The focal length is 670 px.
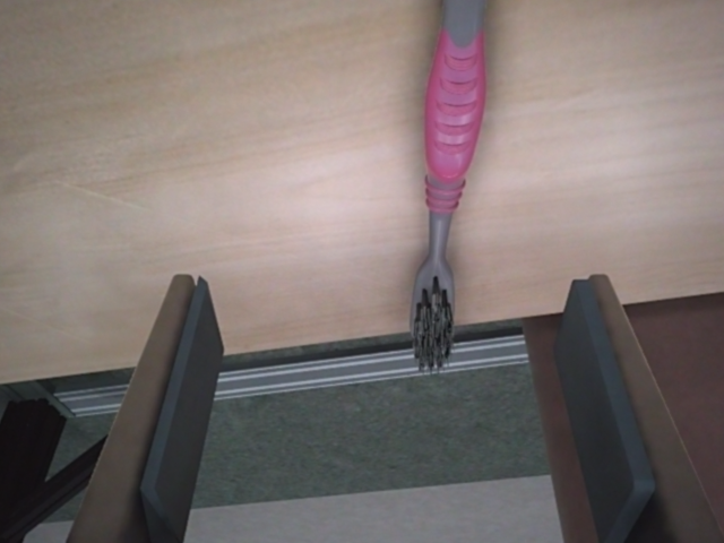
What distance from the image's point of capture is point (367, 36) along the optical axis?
145 mm

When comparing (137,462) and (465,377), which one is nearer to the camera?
(137,462)

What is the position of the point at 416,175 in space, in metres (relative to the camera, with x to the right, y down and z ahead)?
(0.014, -0.025, 0.172)

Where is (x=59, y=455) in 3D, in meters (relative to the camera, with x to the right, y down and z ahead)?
(-0.677, 0.412, 1.510)

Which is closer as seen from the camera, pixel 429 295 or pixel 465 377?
pixel 429 295

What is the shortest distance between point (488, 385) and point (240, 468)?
2.077ft

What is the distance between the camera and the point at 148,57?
14.9 cm

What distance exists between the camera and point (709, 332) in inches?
15.26

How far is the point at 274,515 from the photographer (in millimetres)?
1749

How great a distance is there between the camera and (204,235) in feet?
0.620

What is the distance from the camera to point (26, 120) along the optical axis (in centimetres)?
16.2

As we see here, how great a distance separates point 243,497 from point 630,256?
1615mm

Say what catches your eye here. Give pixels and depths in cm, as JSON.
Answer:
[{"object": "toothbrush", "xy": [451, 117], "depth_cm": 14.4}]

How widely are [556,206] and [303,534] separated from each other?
183.1 centimetres

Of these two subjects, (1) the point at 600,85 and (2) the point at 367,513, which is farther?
(2) the point at 367,513

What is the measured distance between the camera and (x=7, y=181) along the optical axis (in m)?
0.176

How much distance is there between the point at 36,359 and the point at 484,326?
38.69 inches

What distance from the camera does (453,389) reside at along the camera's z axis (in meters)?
1.303
